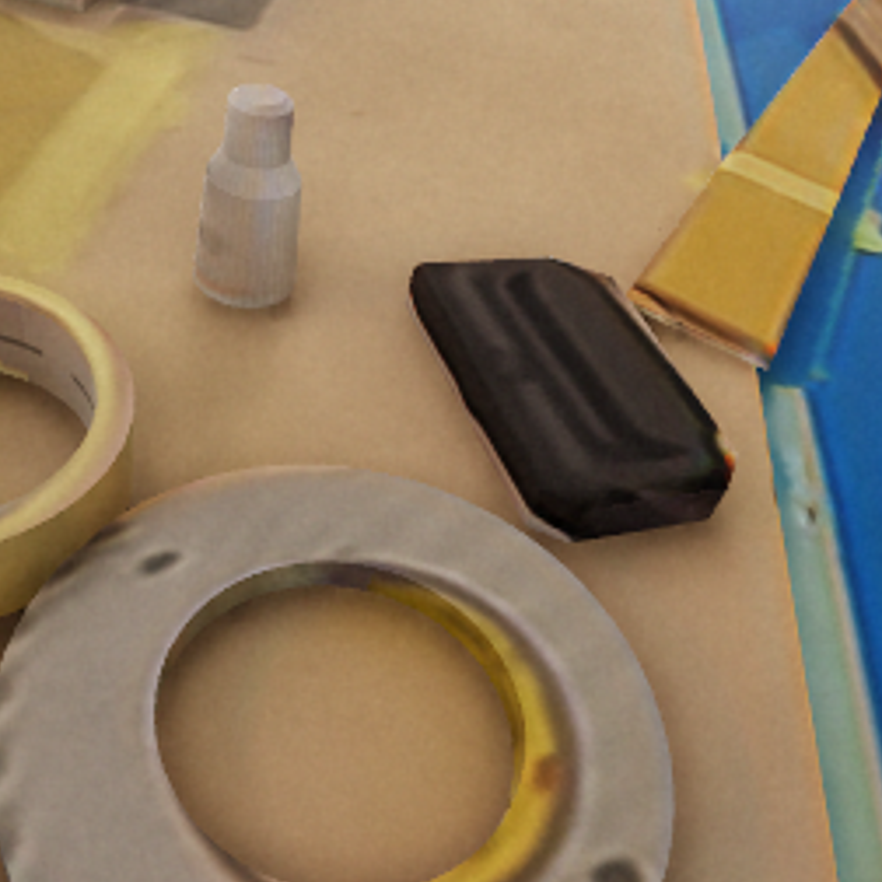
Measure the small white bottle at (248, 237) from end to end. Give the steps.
Actual size: about 4.2 cm
Endpoints: (240, 307), (257, 168)
Apparent size = sqrt((257 - 240)^2 + (307 - 168)^2) = 140 px
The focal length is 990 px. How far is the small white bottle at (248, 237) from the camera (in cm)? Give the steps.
Depth = focal length * actual size / apparent size = 990 * 4.2 / 140 = 29.7 cm
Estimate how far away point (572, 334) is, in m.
0.289
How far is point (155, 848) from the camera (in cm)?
17.5
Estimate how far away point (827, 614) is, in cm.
27.0
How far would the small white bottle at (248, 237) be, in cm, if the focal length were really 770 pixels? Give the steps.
Depth = focal length * actual size / apparent size = 770 * 4.2 / 140 = 23.1 cm
